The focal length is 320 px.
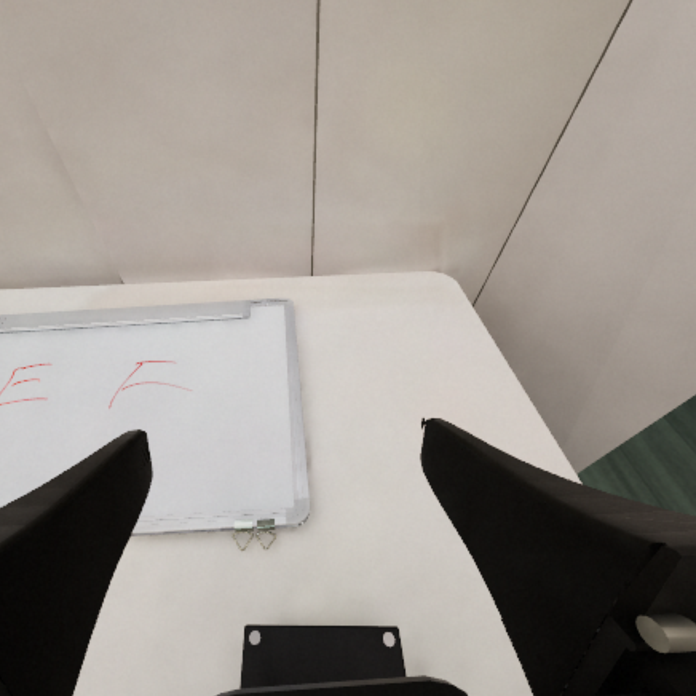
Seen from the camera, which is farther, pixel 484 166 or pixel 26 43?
pixel 484 166

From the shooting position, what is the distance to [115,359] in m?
0.438

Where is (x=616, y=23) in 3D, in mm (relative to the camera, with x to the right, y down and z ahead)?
(319, -407, 541)

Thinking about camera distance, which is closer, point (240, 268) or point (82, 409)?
point (82, 409)

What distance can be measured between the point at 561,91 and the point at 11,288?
3.445ft

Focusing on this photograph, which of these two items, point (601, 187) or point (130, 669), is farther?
point (601, 187)

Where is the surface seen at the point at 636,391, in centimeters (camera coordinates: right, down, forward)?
(53.6, 10.4, 76.6)

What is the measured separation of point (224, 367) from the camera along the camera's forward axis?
0.454m

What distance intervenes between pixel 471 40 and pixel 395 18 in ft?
0.356

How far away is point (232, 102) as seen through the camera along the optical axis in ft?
1.509

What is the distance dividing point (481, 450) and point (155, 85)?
60.3 centimetres

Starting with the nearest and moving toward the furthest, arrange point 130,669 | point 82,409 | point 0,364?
point 130,669, point 82,409, point 0,364

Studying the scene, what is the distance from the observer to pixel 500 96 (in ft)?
1.813

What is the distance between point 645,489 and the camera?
1269 mm

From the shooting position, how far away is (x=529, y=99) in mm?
571

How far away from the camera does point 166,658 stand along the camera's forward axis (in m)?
0.224

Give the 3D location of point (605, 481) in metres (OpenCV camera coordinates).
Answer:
(0.826, 0.484, 1.269)

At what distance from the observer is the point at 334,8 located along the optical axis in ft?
1.374

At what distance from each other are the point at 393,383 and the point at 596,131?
489 millimetres

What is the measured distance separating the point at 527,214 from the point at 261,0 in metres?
0.547

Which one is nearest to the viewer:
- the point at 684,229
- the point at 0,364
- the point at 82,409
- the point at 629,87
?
the point at 82,409

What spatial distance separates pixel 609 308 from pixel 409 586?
639 millimetres

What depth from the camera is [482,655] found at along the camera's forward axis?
10.87 inches
